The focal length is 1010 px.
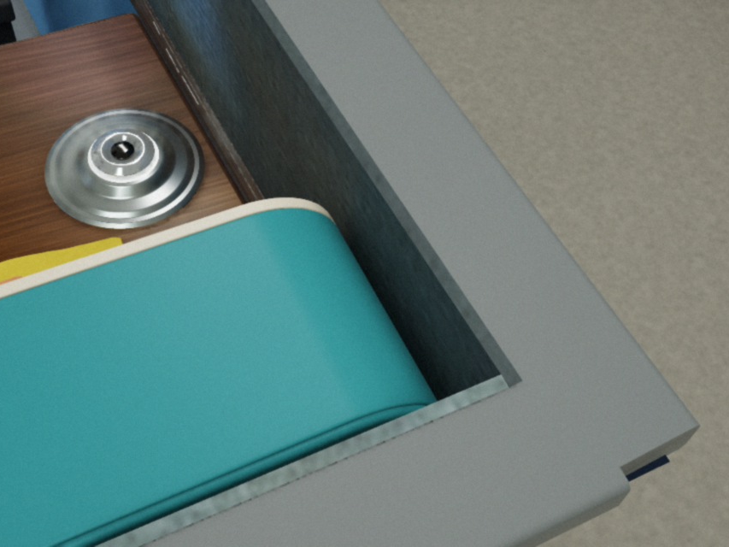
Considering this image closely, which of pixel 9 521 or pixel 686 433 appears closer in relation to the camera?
pixel 9 521

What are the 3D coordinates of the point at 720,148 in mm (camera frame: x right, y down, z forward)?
(566, -199, 1592)

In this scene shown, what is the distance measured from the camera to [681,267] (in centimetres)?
145.5

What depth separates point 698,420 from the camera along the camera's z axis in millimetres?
1319

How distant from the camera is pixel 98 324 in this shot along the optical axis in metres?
0.37

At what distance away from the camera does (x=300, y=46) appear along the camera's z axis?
17.37 inches

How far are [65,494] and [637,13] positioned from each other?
63.86 inches

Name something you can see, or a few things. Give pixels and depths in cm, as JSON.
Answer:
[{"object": "silver pot lid", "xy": [109, 181], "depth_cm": 57.8}]

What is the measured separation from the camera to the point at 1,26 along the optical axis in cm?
78.1

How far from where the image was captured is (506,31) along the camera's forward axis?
1705 millimetres

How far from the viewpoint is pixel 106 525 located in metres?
0.33

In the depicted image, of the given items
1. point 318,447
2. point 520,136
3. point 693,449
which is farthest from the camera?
point 520,136

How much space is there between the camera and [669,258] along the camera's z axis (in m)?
1.46

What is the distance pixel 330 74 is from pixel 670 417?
20.0 cm

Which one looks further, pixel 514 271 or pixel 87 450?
pixel 514 271

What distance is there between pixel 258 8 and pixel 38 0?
79.4cm

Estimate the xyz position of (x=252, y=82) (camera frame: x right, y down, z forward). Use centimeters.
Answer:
(-5.5, -9.4, 49.9)

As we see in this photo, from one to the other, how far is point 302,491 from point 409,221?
4.59 inches
